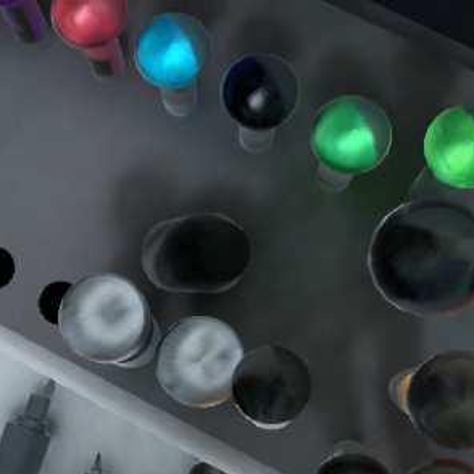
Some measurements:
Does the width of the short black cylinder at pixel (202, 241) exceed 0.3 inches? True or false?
True.
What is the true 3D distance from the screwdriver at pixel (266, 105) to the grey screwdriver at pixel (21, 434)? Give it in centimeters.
Approx. 16.1 centimeters.
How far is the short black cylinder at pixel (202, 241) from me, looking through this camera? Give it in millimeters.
Approx. 282 millimeters.
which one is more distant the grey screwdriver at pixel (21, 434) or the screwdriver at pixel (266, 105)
The grey screwdriver.
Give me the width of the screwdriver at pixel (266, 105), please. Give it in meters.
Approx. 0.016 meters.
